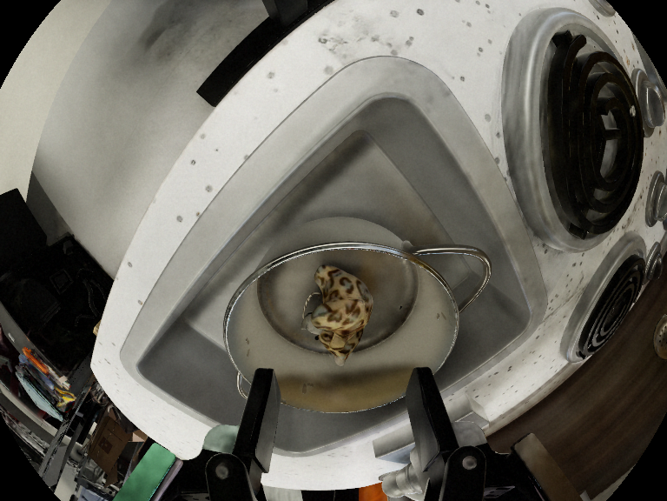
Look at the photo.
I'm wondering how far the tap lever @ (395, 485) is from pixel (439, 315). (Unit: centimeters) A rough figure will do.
about 15 centimetres
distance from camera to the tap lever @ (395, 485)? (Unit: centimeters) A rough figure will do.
about 14 centimetres
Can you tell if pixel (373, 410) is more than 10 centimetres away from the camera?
yep
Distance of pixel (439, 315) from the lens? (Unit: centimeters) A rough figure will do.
about 14 centimetres
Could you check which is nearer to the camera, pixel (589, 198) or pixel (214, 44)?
pixel (589, 198)
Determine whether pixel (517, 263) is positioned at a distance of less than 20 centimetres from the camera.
yep
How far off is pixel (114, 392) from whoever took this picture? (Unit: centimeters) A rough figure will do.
about 15 centimetres
